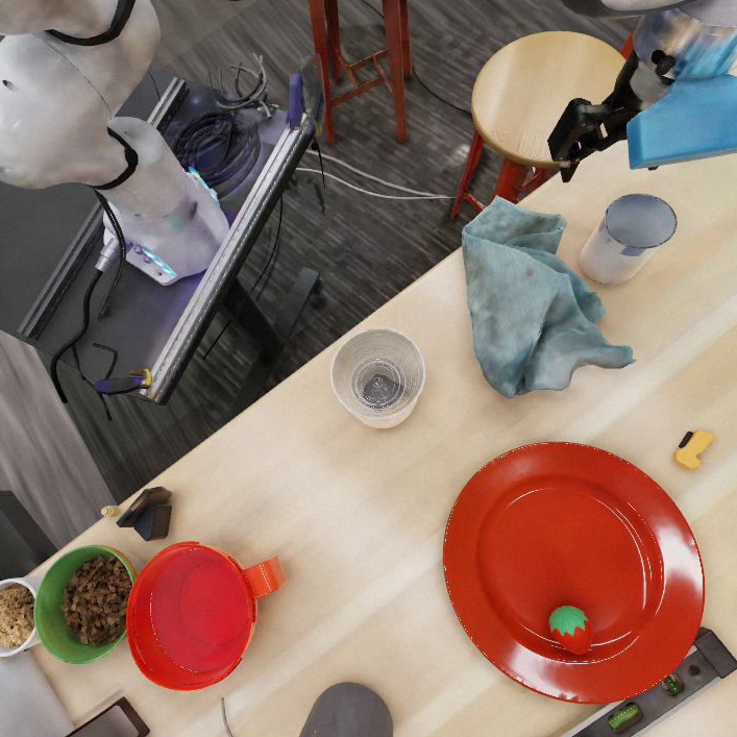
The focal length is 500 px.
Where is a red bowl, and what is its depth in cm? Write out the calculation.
Pixel: (167, 615)
Opposite edges: (138, 575), (251, 639)
Size in the image = √((251 − 138)² + (639 − 575)²) = 130 px
Actual size ≈ 14.1 cm
Depth = focal length × actual size ÷ size in the image = 500 × 14.1 ÷ 130 = 54.2 cm
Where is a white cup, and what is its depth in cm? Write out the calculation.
Pixel: (611, 261)
Opposite edges: (603, 215), (647, 259)
Size in the image = √((647 − 603)² + (259 − 215)²) = 62 px
Actual size ≈ 7.2 cm
Depth = focal length × actual size ÷ size in the image = 500 × 7.2 ÷ 62 = 58.1 cm
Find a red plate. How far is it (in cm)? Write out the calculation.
Pixel: (540, 526)
Opposite edges: (487, 658), (659, 486)
Size in the image = √((659 − 487)² + (658 − 486)²) = 243 px
Actual size ≈ 25.8 cm
Depth = focal length × actual size ÷ size in the image = 500 × 25.8 ÷ 243 = 53.1 cm
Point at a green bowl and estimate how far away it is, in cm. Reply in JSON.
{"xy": [68, 649], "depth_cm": 55.4}
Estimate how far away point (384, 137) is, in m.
1.857
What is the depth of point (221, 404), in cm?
170.1
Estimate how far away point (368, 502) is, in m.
0.594
